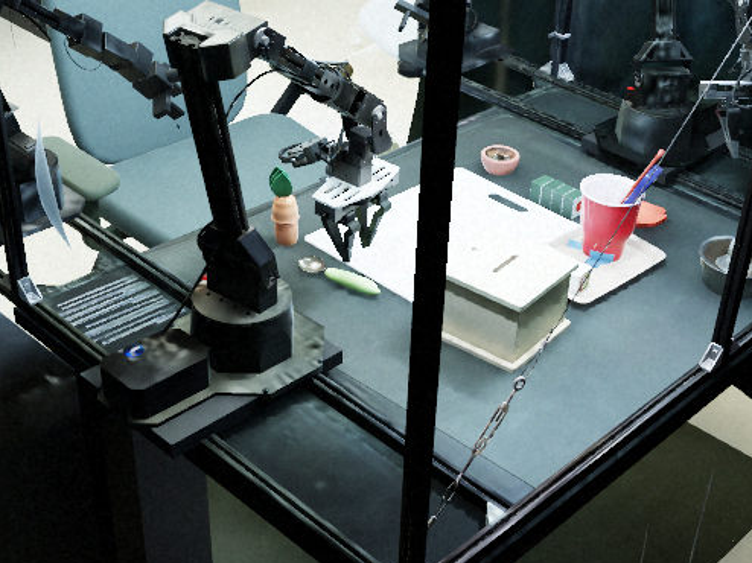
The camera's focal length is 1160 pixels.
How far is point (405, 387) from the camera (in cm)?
150.7
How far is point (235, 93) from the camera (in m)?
2.508
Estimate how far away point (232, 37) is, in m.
1.202
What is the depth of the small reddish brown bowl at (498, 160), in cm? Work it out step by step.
Physical span ≈ 6.5 cm
Opposite edges: (481, 159), (518, 159)
Apparent span = 518 - 481 = 37 px
Depth = focal length · physical span / apparent span = 1160 · 6.5 / 37 = 203.8 cm
